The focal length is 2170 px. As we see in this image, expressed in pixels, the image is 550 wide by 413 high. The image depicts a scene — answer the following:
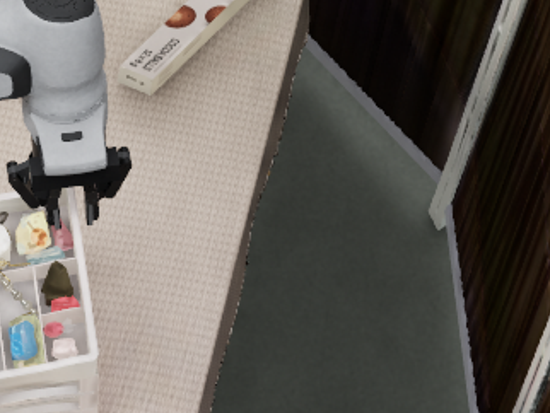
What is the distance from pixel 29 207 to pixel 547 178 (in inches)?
24.29

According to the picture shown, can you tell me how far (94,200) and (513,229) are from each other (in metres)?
0.698

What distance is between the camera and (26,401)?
2.436 m

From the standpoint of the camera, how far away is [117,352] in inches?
102.47

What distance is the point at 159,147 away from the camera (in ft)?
8.895

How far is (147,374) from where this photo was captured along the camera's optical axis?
2596mm

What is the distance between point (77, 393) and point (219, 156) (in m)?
0.413

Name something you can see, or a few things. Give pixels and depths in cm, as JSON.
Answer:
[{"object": "long white box", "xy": [214, 16], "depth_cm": 272.9}]

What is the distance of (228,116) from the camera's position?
8.980ft

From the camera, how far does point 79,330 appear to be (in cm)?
241.1

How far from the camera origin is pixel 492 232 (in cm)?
301.7

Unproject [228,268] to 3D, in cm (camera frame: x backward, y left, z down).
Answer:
(-265.7, 5.7, 7.6)

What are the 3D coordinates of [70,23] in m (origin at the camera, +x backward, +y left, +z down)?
(-2.121, 0.198, -0.179)

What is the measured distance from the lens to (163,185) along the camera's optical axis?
269.2 centimetres

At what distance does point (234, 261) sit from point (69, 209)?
0.299 metres
